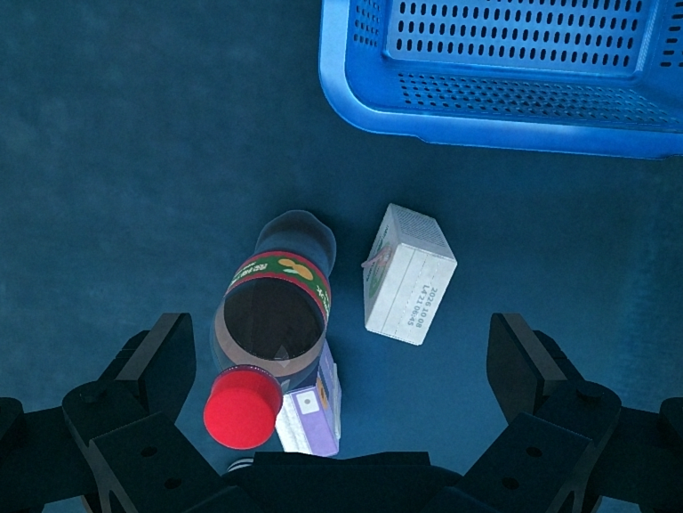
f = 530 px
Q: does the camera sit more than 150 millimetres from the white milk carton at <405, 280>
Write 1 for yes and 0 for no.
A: 1
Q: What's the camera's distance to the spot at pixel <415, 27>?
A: 386 millimetres
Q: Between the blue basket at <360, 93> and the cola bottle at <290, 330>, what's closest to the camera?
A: the cola bottle
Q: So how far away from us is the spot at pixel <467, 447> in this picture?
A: 513 millimetres
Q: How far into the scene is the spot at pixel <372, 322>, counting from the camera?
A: 354 millimetres
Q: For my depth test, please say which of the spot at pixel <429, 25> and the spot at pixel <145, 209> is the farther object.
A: the spot at pixel <145, 209>
